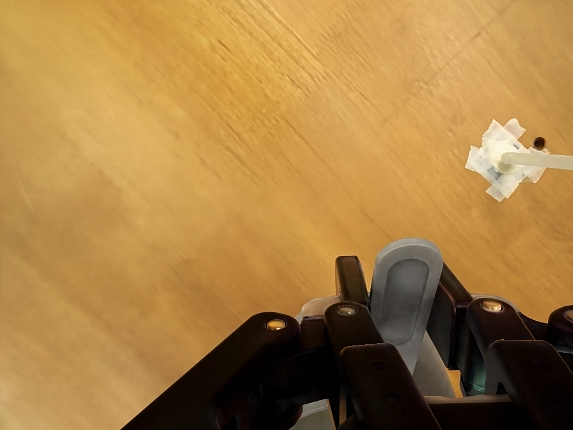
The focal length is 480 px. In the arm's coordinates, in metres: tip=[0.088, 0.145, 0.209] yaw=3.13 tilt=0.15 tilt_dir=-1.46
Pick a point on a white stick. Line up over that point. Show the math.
White stick: at (512, 157)
Where the gripper would land: (345, 208)
Offset right in the picture ≈ 0.104 m
Offset up in the picture ≈ 0.031 m
Picture right, in the arm's axes = (cos(yaw), sin(yaw)) = (cos(3.13), sin(3.13)) = (-1.000, 0.012)
Picture up, in the arm's axes = (-sin(yaw), cos(yaw)) = (-0.012, -1.000)
Move = offset right × picture right + offset up × picture up = 0.104 × (-1.000, 0.012) + 0.031 × (-0.012, -1.000) = (-0.104, -0.030) m
Goal = tip + move = (0.088, 0.145) + (-0.104, -0.030) = (-0.016, 0.115) m
Length of the move = √((-0.104)² + (-0.030)²) = 0.108 m
Lined up to begin with (within 0.02 m)? 0.108 ≥ 0.02, so no
